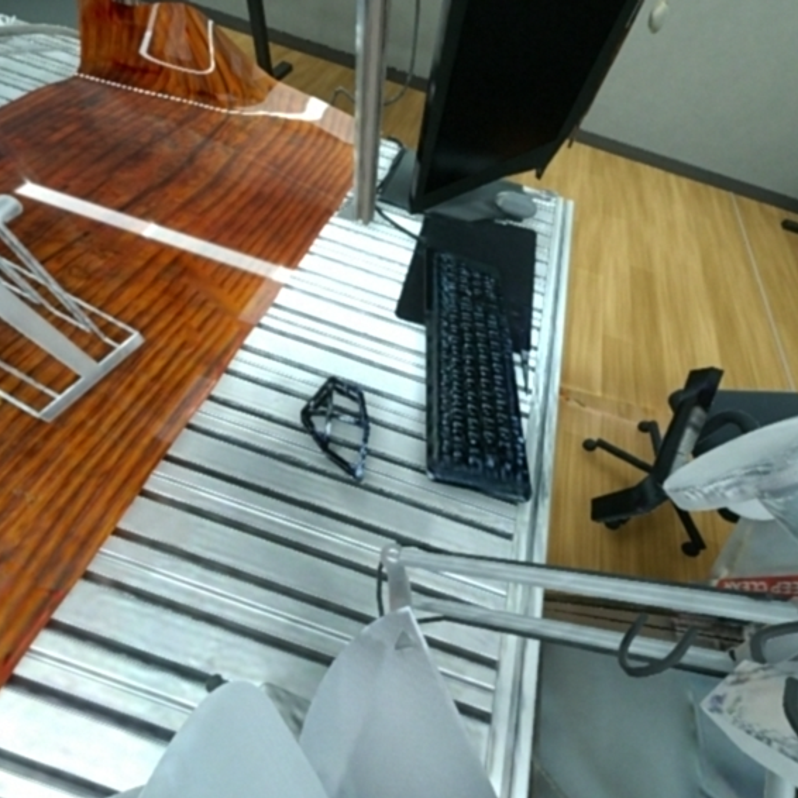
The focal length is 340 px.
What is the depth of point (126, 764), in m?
0.26
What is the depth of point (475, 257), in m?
0.58
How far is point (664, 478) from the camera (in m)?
0.52
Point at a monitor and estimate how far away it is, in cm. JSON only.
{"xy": [495, 50], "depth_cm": 41.8}
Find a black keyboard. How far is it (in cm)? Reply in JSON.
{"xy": [470, 346], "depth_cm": 46.8}
